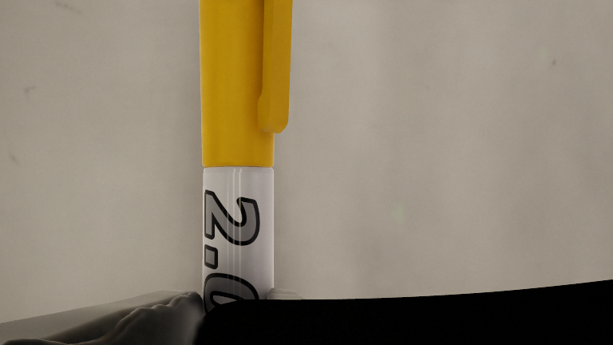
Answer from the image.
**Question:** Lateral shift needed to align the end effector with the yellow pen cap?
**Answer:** Close to 0.3 cm right.

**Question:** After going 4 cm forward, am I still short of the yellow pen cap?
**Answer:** No

